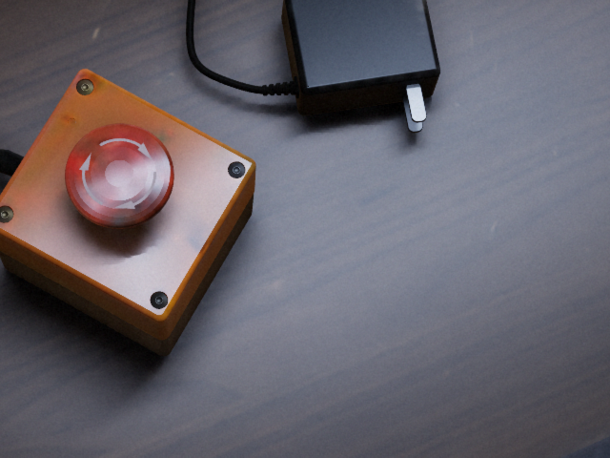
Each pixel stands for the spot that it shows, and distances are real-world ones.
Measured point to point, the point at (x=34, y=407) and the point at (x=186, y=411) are 6 centimetres apart.
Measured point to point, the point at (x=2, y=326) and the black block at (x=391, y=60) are 19 centimetres apart.
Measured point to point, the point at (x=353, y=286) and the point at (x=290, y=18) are 11 centimetres apart.
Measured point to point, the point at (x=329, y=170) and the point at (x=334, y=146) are 1 centimetre apart.
